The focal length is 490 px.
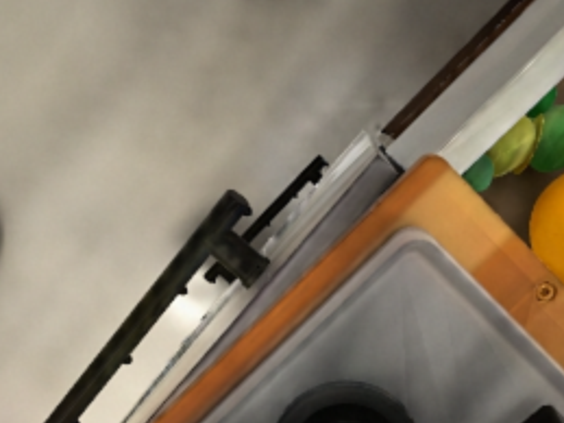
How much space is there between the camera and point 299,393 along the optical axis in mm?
159

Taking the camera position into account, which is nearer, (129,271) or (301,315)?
(301,315)

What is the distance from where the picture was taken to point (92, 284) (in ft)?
2.692

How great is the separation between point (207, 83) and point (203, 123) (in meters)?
0.056

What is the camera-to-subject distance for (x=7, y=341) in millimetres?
862

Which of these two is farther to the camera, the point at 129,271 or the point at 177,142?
the point at 129,271

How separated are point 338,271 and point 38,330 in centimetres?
81.1

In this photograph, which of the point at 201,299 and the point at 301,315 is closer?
the point at 301,315

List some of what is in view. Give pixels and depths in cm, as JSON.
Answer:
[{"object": "black bar handle", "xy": [258, 230], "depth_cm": 58.3}]

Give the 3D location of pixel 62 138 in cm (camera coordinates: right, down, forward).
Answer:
(-31.0, -10.5, 77.9)

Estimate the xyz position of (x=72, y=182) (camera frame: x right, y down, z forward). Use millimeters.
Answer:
(-300, -42, 790)

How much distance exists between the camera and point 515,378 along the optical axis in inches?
5.79

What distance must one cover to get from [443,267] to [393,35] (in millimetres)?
604

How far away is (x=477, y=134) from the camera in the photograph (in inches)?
6.29

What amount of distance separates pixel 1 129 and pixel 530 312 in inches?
31.93

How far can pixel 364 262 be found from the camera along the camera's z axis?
163mm

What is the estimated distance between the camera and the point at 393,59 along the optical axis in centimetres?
68.2

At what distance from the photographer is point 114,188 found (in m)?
0.783
